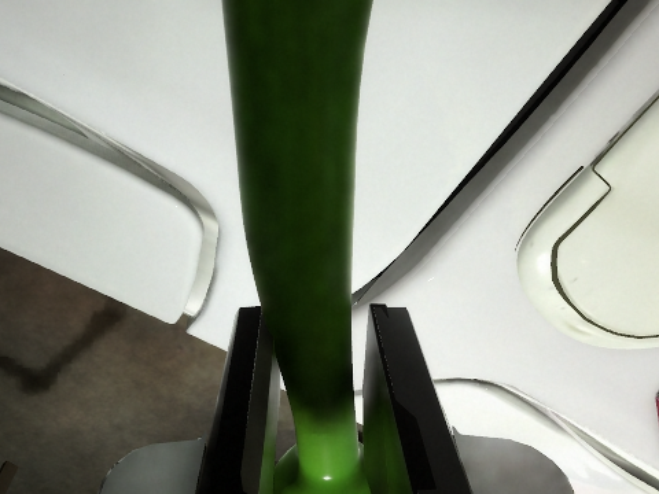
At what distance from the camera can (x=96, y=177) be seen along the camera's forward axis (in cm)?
23.1

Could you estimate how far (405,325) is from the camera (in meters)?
0.080

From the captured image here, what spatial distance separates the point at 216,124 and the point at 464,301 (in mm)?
149

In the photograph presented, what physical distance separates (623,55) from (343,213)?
0.204m

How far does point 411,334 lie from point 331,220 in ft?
0.081

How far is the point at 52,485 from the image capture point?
152.8cm

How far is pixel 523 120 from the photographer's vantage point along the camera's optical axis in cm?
24.1

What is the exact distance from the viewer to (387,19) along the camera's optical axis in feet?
0.657

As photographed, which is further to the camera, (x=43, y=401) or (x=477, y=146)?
(x=43, y=401)

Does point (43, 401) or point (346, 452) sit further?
point (43, 401)

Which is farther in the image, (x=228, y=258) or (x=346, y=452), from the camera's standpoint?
(x=228, y=258)

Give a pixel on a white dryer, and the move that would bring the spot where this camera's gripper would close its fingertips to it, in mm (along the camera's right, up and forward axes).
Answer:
(3, 194), offset (-168, 46, 162)

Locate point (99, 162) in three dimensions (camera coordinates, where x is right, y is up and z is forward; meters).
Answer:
(-0.105, 0.039, 0.224)

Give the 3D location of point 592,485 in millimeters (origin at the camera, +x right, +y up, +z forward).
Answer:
(199, -181, 396)

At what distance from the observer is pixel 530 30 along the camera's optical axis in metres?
0.209

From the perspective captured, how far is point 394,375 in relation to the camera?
0.070 metres

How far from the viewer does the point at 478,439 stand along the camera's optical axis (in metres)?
0.064
